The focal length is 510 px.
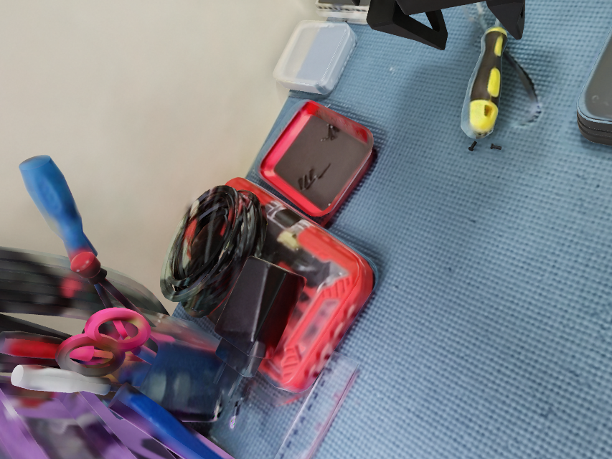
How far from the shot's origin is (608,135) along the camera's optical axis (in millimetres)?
301

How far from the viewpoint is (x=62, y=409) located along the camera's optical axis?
39.8 centimetres

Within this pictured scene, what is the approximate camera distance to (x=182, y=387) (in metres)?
0.37

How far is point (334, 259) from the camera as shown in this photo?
0.37 m

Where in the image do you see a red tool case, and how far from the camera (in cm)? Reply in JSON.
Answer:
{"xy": [332, 277], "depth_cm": 36.8}

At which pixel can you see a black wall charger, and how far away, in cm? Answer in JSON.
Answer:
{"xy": [255, 290], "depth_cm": 36.6}

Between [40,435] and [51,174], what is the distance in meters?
0.18

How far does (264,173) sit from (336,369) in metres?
0.19

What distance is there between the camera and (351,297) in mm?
358

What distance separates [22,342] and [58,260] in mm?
62

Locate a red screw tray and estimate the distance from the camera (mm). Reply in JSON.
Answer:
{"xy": [319, 150], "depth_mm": 446}

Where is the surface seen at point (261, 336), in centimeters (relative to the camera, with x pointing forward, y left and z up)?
(35.4, 3.1, -7.4)

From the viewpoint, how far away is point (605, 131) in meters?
0.30

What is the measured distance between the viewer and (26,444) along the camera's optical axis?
12.51 inches

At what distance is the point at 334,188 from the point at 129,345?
0.644 ft

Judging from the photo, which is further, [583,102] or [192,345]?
[192,345]

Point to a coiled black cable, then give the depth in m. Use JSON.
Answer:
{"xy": [208, 238], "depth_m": 0.426}

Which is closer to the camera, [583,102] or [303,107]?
[583,102]

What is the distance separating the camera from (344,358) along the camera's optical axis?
36.4 cm

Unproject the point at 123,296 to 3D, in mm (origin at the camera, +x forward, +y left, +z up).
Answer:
(353, 125, -46)

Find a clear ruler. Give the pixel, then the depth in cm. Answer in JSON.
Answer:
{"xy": [301, 429], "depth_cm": 36.4}

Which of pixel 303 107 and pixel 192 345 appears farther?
pixel 303 107

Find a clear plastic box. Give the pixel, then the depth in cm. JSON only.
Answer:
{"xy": [317, 67], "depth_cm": 46.0}
